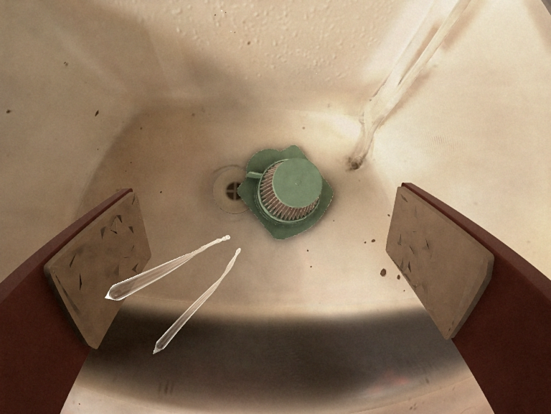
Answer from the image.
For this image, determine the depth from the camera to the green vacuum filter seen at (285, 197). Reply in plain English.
The green vacuum filter seen at (285, 197) lies at roughly 19.9 centimeters from the camera.

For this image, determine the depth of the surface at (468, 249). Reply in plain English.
The surface at (468, 249) lies at roughly 3.8 centimeters from the camera.

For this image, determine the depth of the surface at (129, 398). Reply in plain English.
The surface at (129, 398) lies at roughly 11.8 centimeters from the camera.

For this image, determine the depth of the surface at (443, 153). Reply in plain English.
The surface at (443, 153) lies at roughly 18.1 centimeters from the camera.

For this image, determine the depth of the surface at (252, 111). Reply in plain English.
The surface at (252, 111) lies at roughly 28.0 centimeters from the camera.

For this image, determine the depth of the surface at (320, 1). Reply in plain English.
The surface at (320, 1) lies at roughly 13.9 centimeters from the camera.

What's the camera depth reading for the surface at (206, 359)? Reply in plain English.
Along the camera's viewing axis, the surface at (206, 359) is 17.6 centimeters out.

